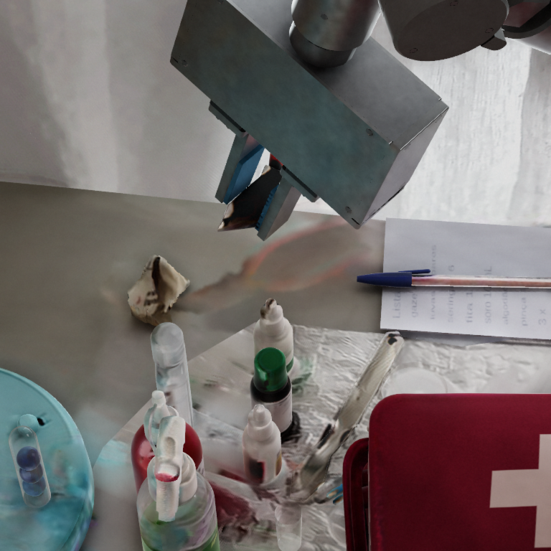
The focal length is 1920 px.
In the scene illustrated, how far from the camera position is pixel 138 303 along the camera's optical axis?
4.075 feet

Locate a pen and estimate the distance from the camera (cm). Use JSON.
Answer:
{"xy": [539, 283], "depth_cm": 125.7}

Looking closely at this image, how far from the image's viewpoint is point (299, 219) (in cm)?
130.7

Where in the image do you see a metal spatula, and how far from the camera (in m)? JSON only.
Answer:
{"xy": [309, 481], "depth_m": 1.172}

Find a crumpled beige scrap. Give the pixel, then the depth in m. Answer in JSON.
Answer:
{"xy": [155, 283], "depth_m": 1.256}

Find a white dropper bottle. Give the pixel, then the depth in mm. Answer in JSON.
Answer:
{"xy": [267, 468], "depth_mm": 1161}

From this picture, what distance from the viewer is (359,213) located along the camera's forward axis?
1.034 meters

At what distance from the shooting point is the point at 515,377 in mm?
1221

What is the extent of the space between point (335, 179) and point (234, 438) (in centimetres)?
23.5

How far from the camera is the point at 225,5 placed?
100.1 cm

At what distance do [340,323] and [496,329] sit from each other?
4.00 inches

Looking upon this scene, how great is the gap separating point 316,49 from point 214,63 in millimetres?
83

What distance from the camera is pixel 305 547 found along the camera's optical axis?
114.9 cm

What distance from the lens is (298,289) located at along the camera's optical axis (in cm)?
127.0

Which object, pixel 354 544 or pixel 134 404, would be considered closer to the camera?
pixel 354 544

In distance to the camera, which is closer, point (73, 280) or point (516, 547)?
point (516, 547)

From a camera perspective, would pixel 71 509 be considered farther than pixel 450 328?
No

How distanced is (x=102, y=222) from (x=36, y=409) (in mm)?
173

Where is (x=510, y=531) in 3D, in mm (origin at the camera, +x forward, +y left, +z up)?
(1042, -128, -139)

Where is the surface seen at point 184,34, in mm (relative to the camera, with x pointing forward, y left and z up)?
(1044, 50, 131)

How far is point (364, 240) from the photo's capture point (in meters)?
1.294
